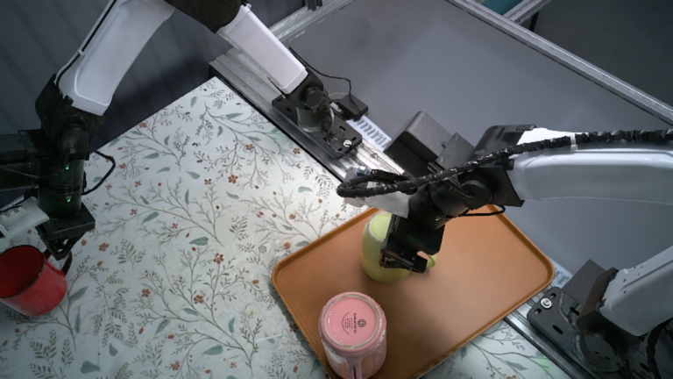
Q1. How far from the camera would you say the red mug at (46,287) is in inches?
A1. 32.7 in

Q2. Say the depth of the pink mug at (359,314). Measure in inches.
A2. 27.6 in

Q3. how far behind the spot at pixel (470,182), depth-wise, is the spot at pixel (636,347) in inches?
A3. 4.9 in

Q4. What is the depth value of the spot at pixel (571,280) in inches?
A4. 32.0 in

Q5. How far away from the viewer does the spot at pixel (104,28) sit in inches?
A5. 26.0 in

